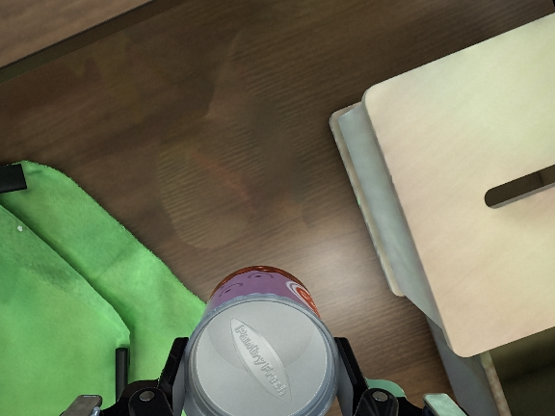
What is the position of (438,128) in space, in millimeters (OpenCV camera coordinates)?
(82, -41, 206)

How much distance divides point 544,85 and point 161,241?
0.267 meters

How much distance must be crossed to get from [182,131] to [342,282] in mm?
176

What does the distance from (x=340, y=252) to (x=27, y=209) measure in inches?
9.85

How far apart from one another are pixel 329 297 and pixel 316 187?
0.090 meters

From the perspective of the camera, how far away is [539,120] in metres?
0.208

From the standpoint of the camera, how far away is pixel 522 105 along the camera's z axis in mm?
207

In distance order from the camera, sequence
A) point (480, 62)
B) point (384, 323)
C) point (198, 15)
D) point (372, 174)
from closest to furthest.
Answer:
point (480, 62)
point (372, 174)
point (198, 15)
point (384, 323)

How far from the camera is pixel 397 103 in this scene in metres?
0.204

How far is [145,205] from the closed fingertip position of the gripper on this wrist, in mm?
174

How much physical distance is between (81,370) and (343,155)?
0.896 ft

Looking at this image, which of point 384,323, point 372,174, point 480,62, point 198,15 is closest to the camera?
point 480,62

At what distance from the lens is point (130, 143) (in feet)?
1.000

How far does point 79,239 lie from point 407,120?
25.8 centimetres

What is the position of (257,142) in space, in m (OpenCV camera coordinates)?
(-0.016, -0.052, 0.309)

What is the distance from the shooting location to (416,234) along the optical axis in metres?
0.212

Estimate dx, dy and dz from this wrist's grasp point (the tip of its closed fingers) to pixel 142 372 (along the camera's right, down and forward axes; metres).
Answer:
(-0.105, 0.070, 0.140)

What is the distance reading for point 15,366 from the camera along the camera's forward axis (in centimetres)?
31.3

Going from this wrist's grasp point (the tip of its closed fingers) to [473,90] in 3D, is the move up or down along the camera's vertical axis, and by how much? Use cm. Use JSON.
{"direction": "up", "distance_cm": 12.6}

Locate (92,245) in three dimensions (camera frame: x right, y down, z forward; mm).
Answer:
(-148, 30, 310)

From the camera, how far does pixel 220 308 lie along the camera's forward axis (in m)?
0.160

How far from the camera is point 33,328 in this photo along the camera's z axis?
31.2 centimetres

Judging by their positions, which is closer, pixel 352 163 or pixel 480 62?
pixel 480 62

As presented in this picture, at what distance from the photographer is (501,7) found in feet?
1.003

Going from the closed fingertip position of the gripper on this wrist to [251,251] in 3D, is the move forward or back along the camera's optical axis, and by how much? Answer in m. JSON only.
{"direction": "forward", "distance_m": 0.134}

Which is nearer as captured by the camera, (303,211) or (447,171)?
(447,171)

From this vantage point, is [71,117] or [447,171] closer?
[447,171]
